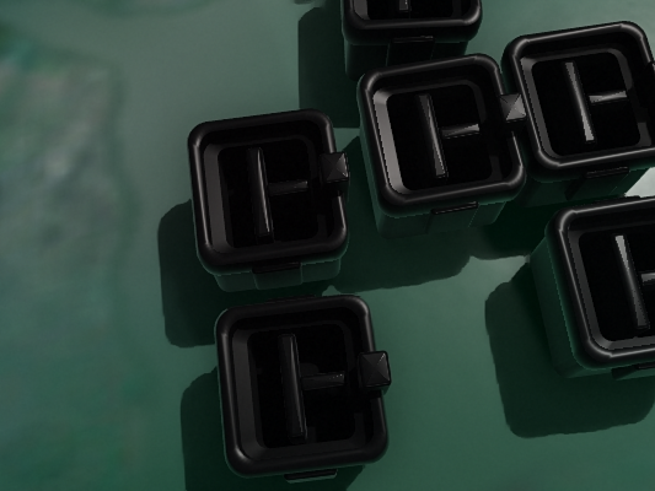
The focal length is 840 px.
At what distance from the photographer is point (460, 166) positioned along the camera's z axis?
17.6cm

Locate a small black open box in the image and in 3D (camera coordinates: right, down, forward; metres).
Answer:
(299, 400), at (-0.005, 0.027, 0.148)

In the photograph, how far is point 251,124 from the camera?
0.16 metres

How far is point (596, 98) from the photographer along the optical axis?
0.17 meters

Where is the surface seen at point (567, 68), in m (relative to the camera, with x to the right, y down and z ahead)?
(0.048, -0.035, 0.168)

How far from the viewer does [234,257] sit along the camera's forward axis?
0.501 feet

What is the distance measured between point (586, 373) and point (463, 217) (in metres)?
0.04

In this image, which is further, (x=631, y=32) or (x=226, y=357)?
(x=631, y=32)

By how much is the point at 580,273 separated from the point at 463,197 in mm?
26

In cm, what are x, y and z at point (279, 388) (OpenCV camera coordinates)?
(-0.9, 2.8, 16.1)

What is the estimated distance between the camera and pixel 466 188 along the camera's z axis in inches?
6.19

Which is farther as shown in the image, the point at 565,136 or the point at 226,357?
the point at 565,136

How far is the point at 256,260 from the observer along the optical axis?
153 millimetres

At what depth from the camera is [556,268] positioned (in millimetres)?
156

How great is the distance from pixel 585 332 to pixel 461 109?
0.06m

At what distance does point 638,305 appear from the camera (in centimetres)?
15.3
